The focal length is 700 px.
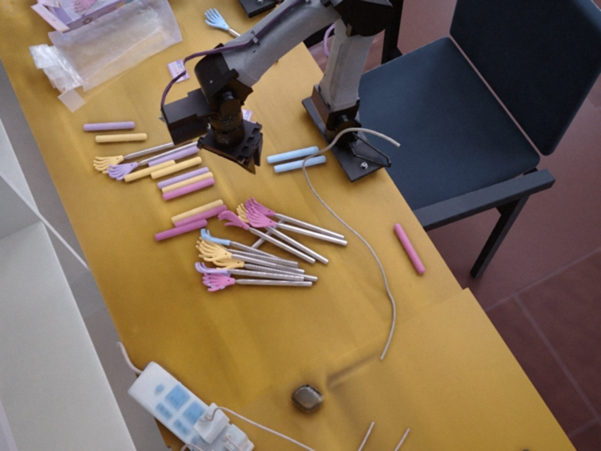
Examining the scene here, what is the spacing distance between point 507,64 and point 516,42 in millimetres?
84

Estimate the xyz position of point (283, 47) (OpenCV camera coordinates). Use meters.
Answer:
(-0.026, -0.264, 1.037)

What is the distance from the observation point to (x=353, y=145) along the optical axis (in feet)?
4.51

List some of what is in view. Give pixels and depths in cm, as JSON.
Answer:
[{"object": "yellow-headed rod", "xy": [220, 253], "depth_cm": 129.3}, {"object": "hand-shaped utensil", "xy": [219, 280], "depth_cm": 128.4}, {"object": "yellow handle", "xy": [158, 174], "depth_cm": 138.1}, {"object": "clear plastic bag", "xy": [155, 44], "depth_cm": 150.8}]

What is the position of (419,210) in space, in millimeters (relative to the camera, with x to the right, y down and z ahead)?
(249, -31, 1457)

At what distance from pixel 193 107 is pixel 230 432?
0.52m

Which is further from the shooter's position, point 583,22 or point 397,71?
point 397,71

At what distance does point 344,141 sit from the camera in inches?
53.51

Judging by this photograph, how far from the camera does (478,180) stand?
169.1cm

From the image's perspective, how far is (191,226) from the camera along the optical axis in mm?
1332

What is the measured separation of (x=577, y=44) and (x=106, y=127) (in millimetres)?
963

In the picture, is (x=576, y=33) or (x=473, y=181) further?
(x=473, y=181)

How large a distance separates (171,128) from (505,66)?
0.93 meters

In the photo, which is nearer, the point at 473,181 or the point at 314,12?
the point at 314,12

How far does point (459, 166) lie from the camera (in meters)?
1.71

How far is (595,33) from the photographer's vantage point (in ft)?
4.37

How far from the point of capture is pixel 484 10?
5.420 feet

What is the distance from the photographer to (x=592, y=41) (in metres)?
1.35
